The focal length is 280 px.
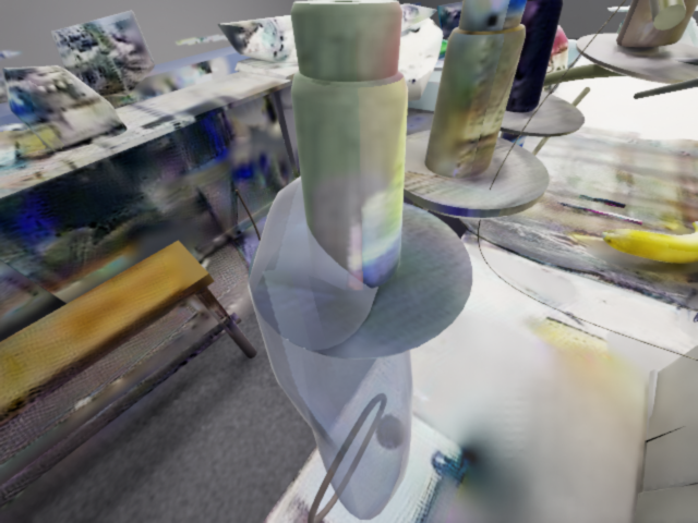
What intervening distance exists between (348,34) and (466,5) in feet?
0.478

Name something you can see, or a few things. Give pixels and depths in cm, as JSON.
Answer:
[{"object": "beige thread cone", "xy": [477, 78], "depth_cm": 18.1}, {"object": "pale thread cone", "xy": [334, 88], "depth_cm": 8.6}, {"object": "yellow banana", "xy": [688, 245], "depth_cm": 40.9}, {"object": "translucent curved sheet", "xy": [357, 342], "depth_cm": 13.6}]

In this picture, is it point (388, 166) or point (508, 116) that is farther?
point (508, 116)

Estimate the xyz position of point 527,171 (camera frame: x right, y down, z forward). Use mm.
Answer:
(146, -74, 233)

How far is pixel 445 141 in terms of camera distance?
0.705ft

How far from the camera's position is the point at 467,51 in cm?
17.4

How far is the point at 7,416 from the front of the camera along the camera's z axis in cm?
71.4

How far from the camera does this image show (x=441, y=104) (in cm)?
20.5

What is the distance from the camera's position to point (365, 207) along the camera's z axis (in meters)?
0.115

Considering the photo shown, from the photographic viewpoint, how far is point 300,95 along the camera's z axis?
93mm

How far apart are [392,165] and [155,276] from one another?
3.625 feet

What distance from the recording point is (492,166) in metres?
0.241

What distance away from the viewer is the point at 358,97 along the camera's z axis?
8.6 cm

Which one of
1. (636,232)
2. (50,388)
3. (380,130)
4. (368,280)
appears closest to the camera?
(380,130)

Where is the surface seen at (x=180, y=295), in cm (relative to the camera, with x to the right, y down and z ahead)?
(-55.5, 11.3, 93.4)

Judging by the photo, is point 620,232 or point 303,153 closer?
point 303,153

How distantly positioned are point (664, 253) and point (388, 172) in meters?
0.542

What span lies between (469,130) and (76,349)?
43.44 inches
